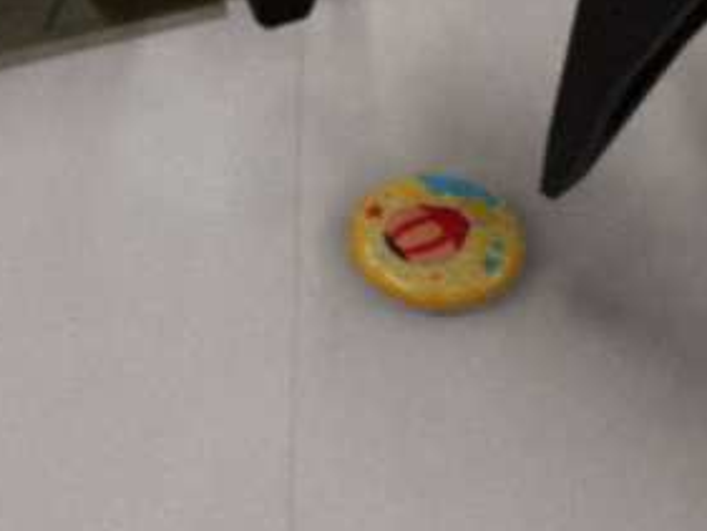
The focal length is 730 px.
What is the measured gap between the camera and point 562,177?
5.04 inches

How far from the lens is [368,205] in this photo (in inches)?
7.23

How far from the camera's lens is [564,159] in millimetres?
123

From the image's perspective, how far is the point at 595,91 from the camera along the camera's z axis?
10.6 centimetres

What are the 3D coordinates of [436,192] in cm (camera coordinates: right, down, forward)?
(2.2, -1.9, 18.6)

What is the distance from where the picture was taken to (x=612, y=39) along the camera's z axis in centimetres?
9.7

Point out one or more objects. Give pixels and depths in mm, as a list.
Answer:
- round yellow badge [418,232]: 176 mm

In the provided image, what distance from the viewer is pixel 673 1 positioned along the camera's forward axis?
85 millimetres

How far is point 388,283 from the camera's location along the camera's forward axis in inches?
6.64

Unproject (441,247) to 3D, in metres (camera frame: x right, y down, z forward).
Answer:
(0.022, -0.004, 0.173)

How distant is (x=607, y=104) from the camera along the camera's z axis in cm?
11.0
